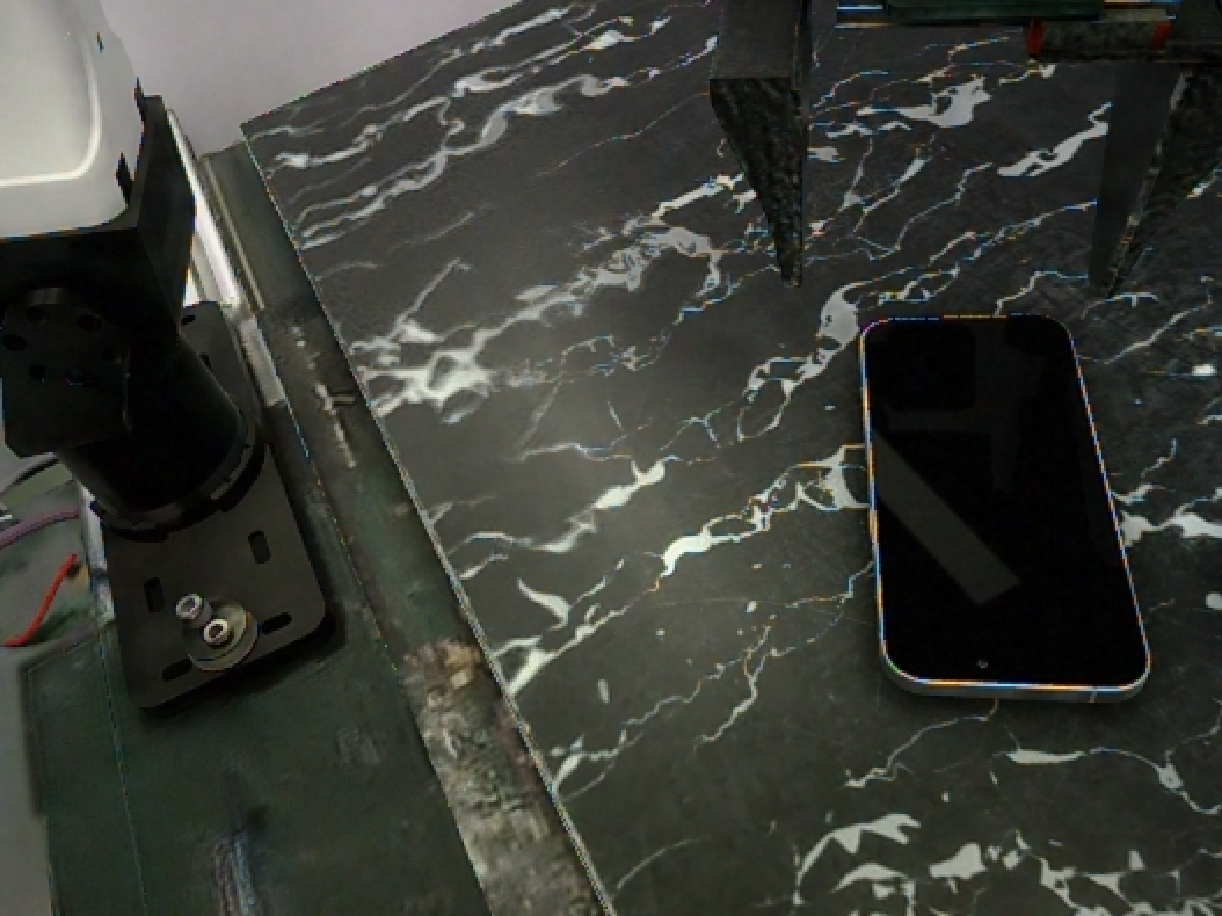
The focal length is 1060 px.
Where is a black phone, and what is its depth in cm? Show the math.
Position in the image: (993, 492)
Edge pixels: (869, 521), (1112, 502)
Span in pixels = sqrt((1112 - 869)**2 + (521 - 502)**2) = 244 px
Physical span ~ 7.2 cm
Depth = focal length * physical span / span in pixels = 1060 * 7.2 / 244 = 31.3 cm
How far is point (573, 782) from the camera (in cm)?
31.5
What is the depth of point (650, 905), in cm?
28.8
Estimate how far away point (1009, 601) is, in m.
0.309
